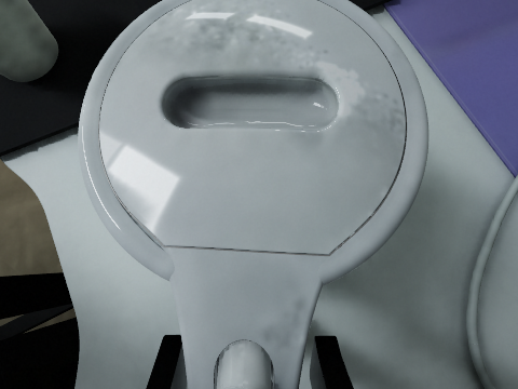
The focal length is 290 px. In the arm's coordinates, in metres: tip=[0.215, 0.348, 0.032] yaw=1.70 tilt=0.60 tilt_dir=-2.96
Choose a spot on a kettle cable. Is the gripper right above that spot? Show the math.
Kettle cable: at (508, 193)
Going straight down, the gripper lands at: (250, 340)
Error right in the image ≈ 0.214 m
Error up in the image ≈ 0.088 m
Image right, in the arm's axes = (cos(yaw), sin(yaw)) = (cos(1.70), sin(1.70)) = (-0.129, 0.992)
Image up, in the arm's axes = (-sin(yaw), cos(yaw)) = (-0.992, -0.129)
Move = error right × image right + error up × image up = 0.214 × (-0.129, 0.992) + 0.088 × (-0.992, -0.129) = (-0.115, 0.201) m
Goal = tip + move = (0.215, 0.348) + (-0.115, 0.201) = (0.100, 0.549) m
Length of the move = √((-0.115)² + 0.201²) = 0.232 m
Lined up (within 0.02 m)? 0.232 ≥ 0.02, so no
